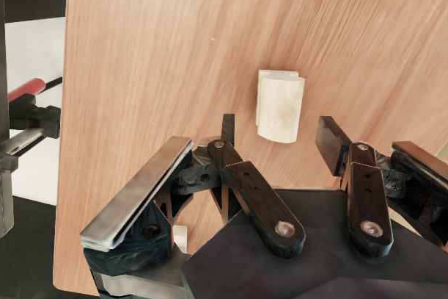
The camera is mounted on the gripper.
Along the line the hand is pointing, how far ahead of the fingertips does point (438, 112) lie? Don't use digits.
two inches

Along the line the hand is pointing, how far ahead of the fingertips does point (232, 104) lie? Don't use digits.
two inches

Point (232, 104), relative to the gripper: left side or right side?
left

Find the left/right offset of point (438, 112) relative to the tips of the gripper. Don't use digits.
right six inches

